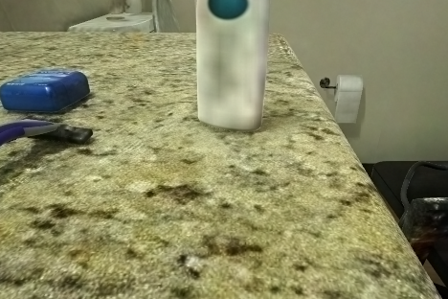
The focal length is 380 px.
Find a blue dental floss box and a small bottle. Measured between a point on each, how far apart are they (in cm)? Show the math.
Blue dental floss box: at (48, 91), depth ≈ 24.1 cm
Small bottle: at (221, 103), depth ≈ 21.6 cm
Difference in the image plane ≈ 11.2 cm
Depth difference = 24.1 - 21.6 = 2.5 cm
Straight-line distance = √(difference in the image plane² + depth difference²) = √(11.2² + 2.5²) = 11.5 cm
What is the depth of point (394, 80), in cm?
169.5
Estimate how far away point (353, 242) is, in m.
0.13
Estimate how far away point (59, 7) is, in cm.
102.6
